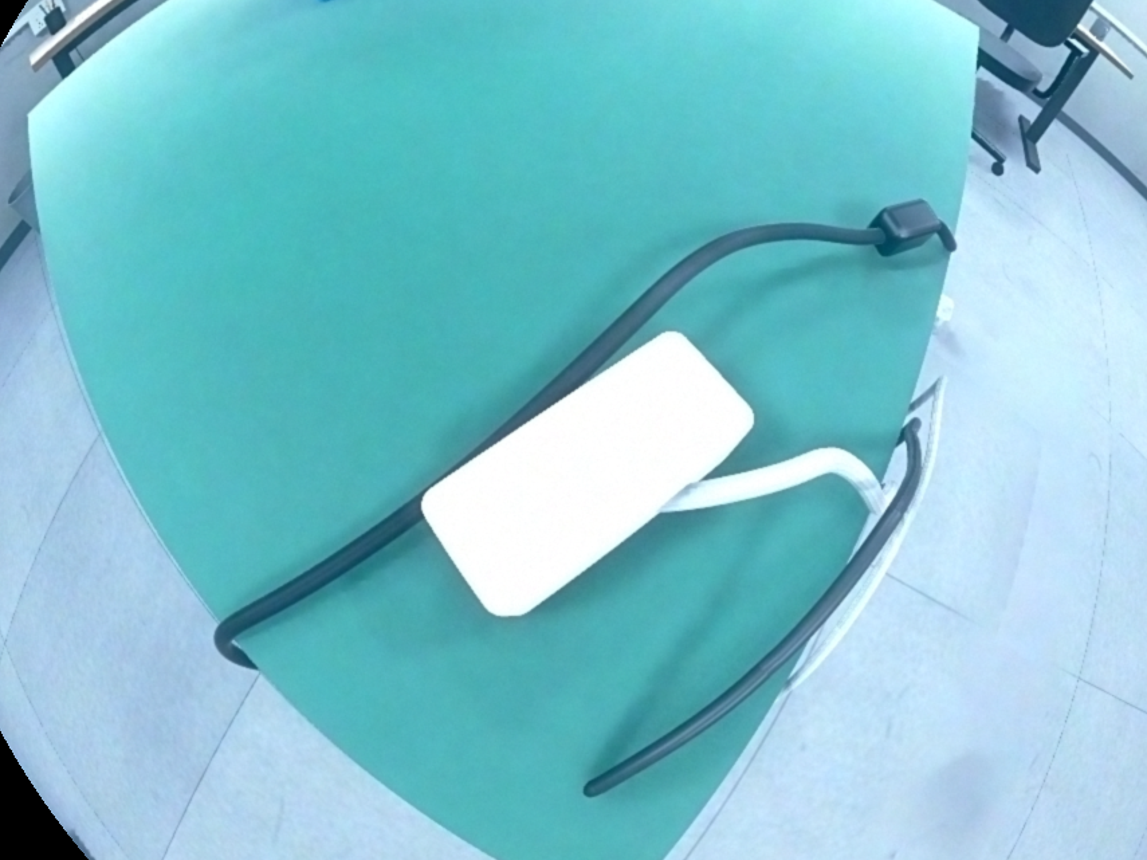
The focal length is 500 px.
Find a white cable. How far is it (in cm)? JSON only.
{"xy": [851, 467], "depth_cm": 8.5}
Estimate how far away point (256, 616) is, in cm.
7.0
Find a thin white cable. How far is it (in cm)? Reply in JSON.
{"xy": [861, 601], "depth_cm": 8.3}
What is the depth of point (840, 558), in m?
0.094
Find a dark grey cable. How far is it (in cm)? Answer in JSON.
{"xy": [896, 509], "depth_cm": 7.7}
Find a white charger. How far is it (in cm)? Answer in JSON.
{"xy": [562, 517], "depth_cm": 7.3}
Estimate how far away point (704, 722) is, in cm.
6.7
